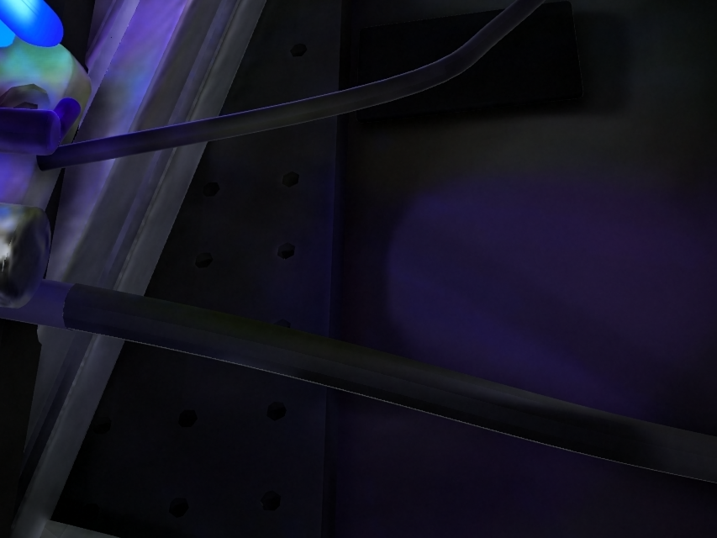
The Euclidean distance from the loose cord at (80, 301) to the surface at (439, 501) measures 10.7 cm.
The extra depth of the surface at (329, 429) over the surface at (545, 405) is 4.9 cm.
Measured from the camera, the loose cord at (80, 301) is 28.0 cm away.
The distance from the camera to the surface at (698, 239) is 33.9 cm.
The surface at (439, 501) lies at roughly 31.8 cm from the camera.
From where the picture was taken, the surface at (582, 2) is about 39.2 cm away.
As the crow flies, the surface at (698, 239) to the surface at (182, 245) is 14.9 cm.
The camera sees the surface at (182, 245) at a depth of 36.5 cm.
